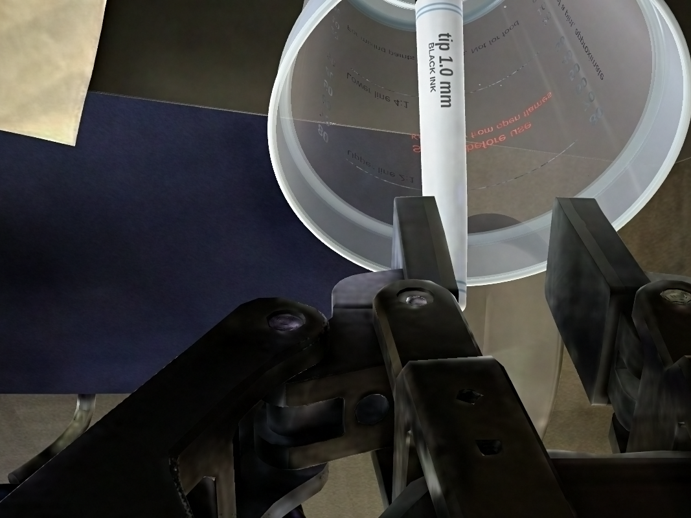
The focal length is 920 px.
Taking depth into account, the spot at (285, 354) and the spot at (571, 445) are 1639 mm apart.
In camera coordinates, the spot at (285, 354) has a depth of 118 mm.
The spot at (572, 265) lies at roughly 159 mm from the camera.
In camera coordinates, the spot at (571, 445) has a depth of 1671 mm.
The spot at (73, 359) lies at a distance from the spot at (87, 352) of about 16 mm.
The distance between the camera and the spot at (87, 352) comes out to 779 mm.
